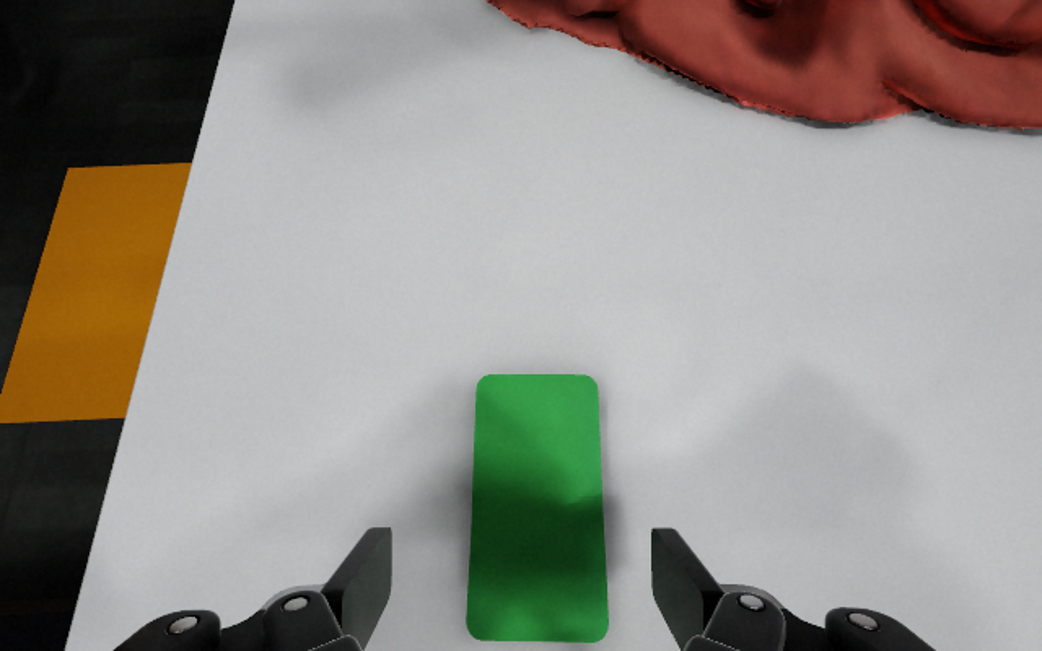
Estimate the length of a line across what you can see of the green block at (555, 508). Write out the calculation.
True size ~ 5.3 cm
Opposite edges: (472, 508), (601, 508)
Apparent size = 601 - 472 = 129 px
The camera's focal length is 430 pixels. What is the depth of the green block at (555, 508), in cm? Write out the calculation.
Depth = focal length * true size / apparent size = 430 * 5.3 / 129 = 17.7 cm
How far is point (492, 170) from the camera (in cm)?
24.7
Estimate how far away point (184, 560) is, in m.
0.193
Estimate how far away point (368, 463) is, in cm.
20.3
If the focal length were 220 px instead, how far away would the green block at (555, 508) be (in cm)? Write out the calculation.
Depth = focal length * true size / apparent size = 220 * 5.3 / 129 = 9.0 cm
